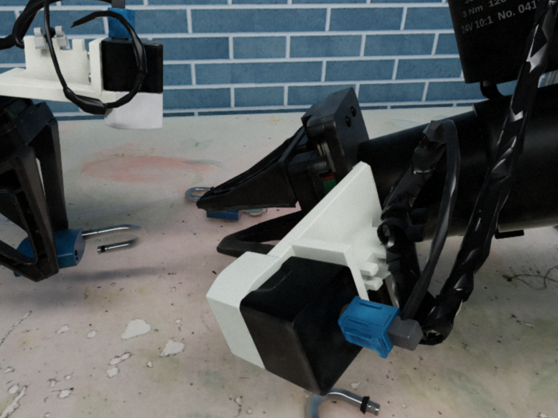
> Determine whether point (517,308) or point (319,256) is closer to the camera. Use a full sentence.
Of point (517,308) and point (319,256), the camera is closer to point (319,256).
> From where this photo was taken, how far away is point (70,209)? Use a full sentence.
Point (70,209) sits 45.7 cm from the camera.
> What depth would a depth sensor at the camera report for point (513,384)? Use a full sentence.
From the lens, point (513,384) is about 29.6 cm away.
